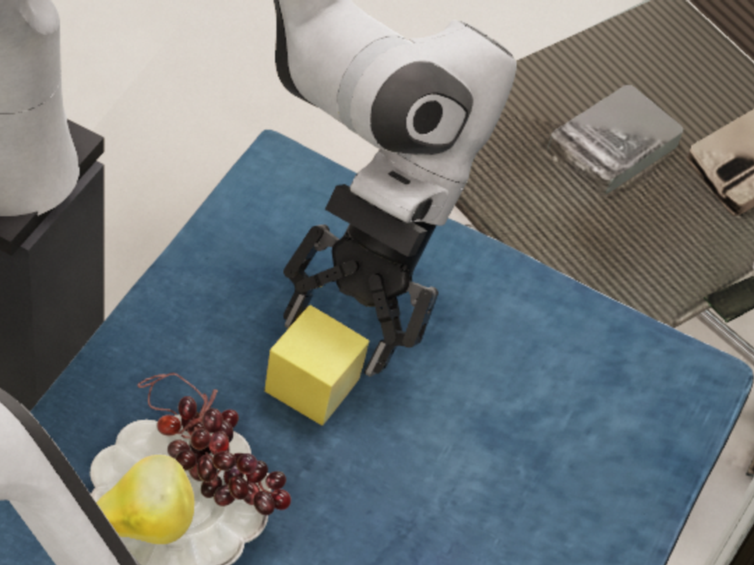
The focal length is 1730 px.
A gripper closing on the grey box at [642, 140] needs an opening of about 0.1 m.
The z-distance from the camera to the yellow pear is 1.5 m.
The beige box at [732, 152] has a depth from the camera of 2.3 m.
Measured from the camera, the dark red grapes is 1.6 m away.
